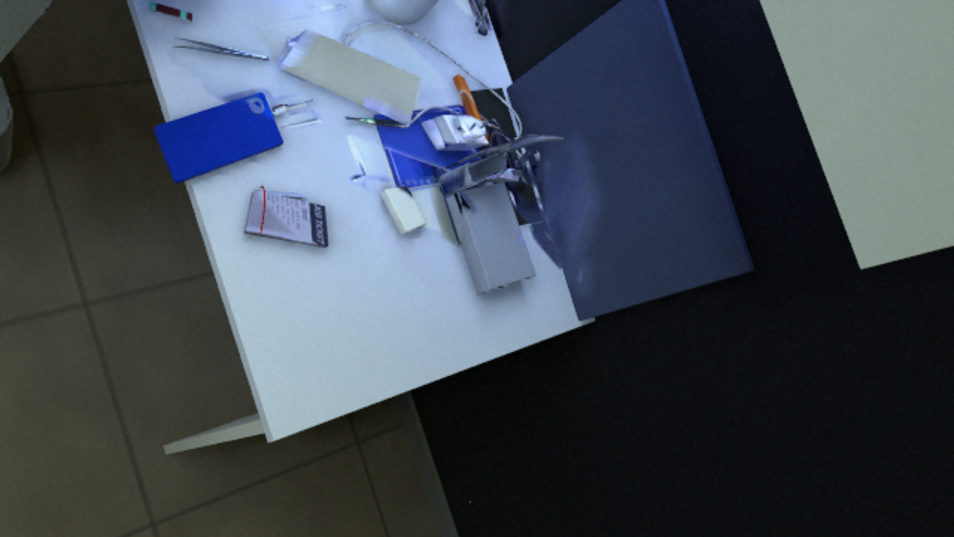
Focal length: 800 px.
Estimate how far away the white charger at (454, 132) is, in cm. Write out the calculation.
Real size: about 8.9 cm
Endpoints: (426, 132), (487, 132)
Apparent size = 487 - 426 = 61 px
Depth = focal length * real size / apparent size = 800 * 8.9 / 61 = 116.7 cm
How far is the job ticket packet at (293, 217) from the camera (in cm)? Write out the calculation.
Real size: about 9.7 cm
Endpoints: (249, 209), (326, 224)
Apparent size = sqrt((326 - 249)^2 + (224 - 209)^2) = 78 px
Depth = focal length * real size / apparent size = 800 * 9.7 / 78 = 99.5 cm
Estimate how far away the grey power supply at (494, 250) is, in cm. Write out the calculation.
Real size: about 14.4 cm
Endpoints: (473, 188), (507, 286)
Apparent size = sqrt((507 - 473)^2 + (286 - 188)^2) = 104 px
Depth = focal length * real size / apparent size = 800 * 14.4 / 104 = 110.8 cm
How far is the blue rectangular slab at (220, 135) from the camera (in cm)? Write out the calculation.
Real size: about 14.6 cm
Endpoints: (164, 156), (273, 116)
Apparent size = sqrt((273 - 164)^2 + (156 - 116)^2) = 116 px
Depth = focal length * real size / apparent size = 800 * 14.6 / 116 = 100.7 cm
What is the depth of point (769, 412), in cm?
100.1
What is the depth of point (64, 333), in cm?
152.0
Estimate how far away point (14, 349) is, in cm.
147.2
